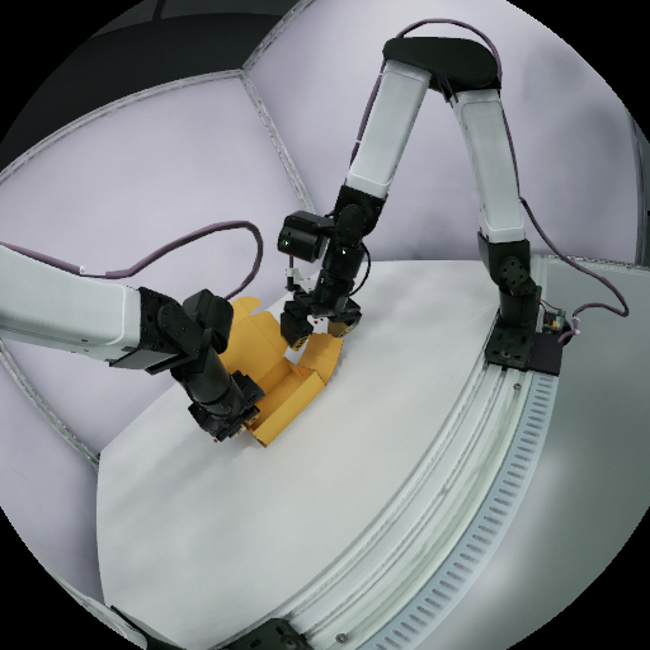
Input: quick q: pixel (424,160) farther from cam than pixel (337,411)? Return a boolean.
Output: True
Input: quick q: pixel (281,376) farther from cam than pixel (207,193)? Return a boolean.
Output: False
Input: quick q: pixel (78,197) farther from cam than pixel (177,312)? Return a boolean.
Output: True
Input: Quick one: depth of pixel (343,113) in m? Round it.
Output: 0.59
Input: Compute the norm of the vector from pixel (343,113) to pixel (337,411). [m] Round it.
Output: 0.80
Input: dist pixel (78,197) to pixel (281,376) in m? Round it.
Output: 0.80
